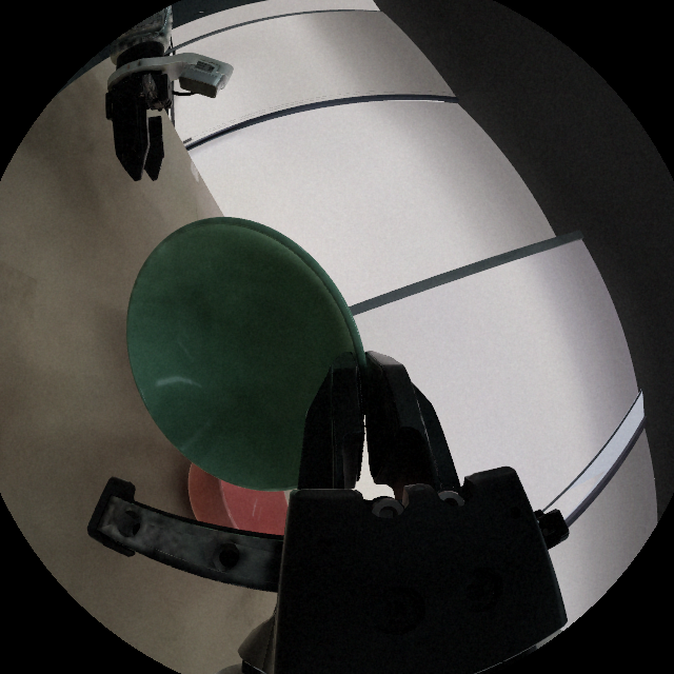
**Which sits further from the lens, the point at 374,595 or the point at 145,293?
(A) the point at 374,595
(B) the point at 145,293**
(B)

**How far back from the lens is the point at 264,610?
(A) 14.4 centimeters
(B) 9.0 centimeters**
(A)

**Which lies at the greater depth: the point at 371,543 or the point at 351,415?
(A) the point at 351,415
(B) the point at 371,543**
(A)

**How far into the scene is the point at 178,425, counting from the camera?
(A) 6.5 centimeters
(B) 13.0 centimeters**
(B)

